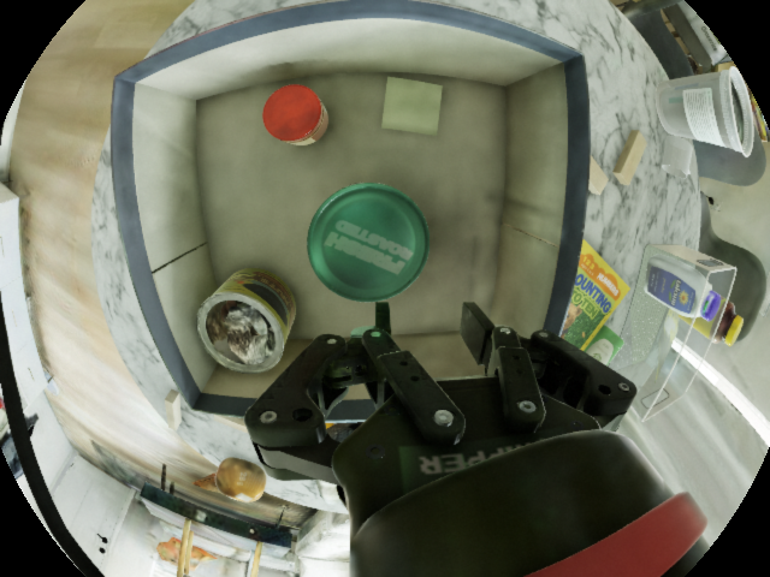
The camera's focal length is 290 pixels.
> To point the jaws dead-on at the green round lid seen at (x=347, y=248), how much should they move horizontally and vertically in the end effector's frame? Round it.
left by 0.05 m and up by 0.03 m
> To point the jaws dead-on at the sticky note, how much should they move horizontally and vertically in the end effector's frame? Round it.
right by 0.01 m and up by 0.16 m
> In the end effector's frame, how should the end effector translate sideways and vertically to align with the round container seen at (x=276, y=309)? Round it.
left by 0.11 m and down by 0.02 m
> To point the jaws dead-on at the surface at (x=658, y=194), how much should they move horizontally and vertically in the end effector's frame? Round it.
right by 0.39 m and up by 0.11 m
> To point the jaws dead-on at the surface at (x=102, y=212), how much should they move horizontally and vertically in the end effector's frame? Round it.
left by 0.36 m and up by 0.09 m
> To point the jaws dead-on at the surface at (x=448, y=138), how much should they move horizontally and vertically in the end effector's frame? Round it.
right by 0.04 m and up by 0.12 m
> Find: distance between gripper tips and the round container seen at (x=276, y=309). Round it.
0.13 m
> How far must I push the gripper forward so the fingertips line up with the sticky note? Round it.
0.10 m
